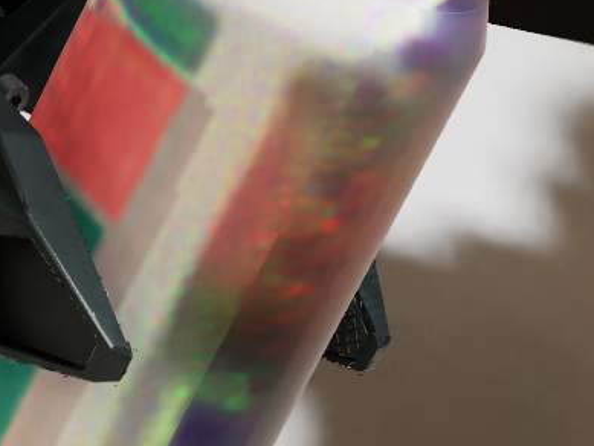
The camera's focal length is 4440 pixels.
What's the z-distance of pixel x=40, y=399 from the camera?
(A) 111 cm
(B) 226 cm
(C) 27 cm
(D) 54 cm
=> (D)
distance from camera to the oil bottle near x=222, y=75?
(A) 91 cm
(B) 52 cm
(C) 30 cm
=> (B)
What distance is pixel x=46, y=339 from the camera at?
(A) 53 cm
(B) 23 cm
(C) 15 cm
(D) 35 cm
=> (A)
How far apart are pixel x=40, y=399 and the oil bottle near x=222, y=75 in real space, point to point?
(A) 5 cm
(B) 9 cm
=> (A)
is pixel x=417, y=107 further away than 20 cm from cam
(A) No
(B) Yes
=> (B)
